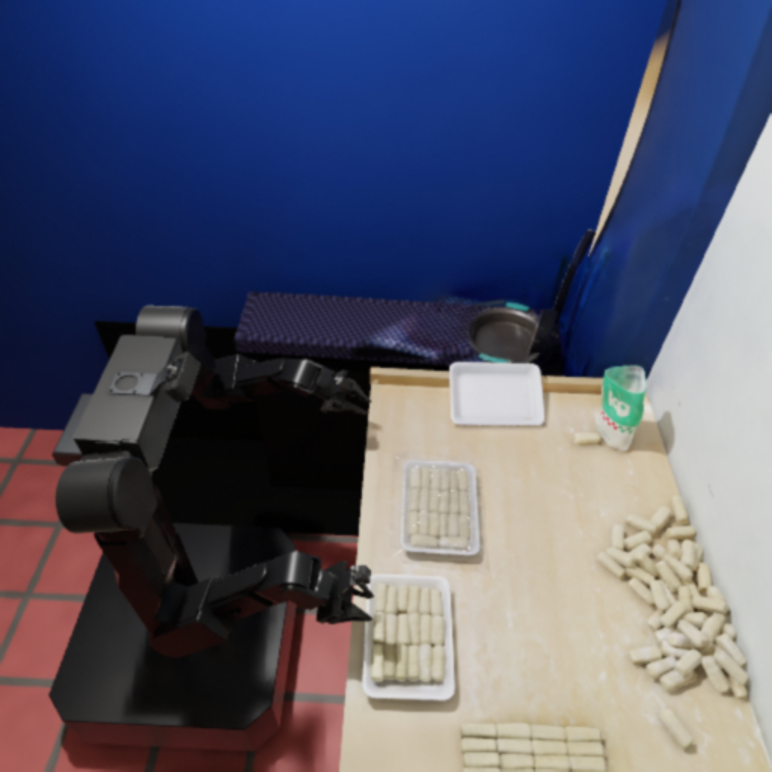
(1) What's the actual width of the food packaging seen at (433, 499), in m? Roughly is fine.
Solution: 0.2 meters.
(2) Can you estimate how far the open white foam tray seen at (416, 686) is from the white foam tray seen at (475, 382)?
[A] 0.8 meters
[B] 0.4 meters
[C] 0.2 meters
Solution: [A]
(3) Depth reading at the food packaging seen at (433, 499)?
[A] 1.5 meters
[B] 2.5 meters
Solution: [A]
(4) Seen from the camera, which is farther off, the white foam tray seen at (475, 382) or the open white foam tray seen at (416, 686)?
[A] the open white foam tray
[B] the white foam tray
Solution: [B]
